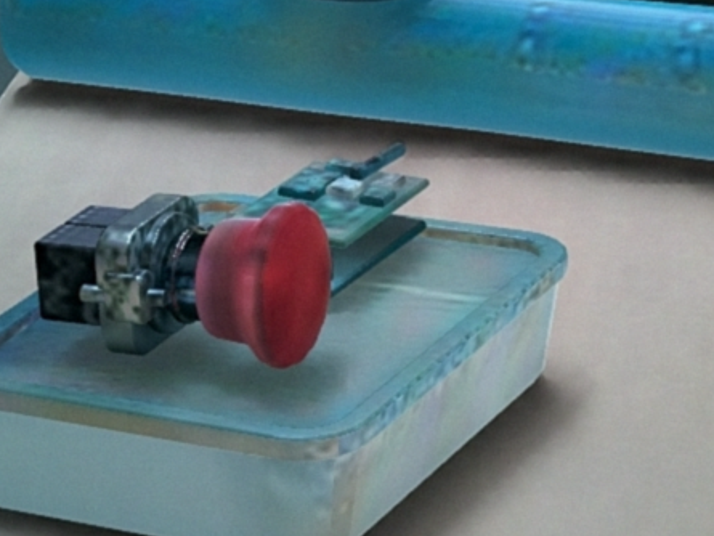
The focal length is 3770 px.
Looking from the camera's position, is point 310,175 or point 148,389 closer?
point 148,389

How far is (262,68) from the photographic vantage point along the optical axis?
1150mm

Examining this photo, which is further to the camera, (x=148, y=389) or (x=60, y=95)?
(x=60, y=95)

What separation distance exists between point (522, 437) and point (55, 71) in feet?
1.012

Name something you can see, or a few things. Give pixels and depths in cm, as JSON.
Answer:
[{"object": "blue film roll", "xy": [188, 20], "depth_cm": 115.7}]

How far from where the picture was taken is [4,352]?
2.966 ft

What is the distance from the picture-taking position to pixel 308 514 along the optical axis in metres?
0.856

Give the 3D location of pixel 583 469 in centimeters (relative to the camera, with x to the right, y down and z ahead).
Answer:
(5.5, 4.9, 91.2)

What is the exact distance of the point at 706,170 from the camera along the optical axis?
1.112m

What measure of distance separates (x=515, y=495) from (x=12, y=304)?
0.186 meters

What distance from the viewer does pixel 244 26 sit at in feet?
3.772

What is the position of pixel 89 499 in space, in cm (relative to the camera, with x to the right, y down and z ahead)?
(-6.3, 5.4, 88.1)

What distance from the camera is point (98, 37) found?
3.839 ft

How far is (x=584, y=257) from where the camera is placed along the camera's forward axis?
3.435ft

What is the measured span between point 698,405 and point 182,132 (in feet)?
0.858

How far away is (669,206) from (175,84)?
0.574ft

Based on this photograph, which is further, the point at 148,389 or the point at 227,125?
the point at 227,125

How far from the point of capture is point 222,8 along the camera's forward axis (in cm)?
115.3
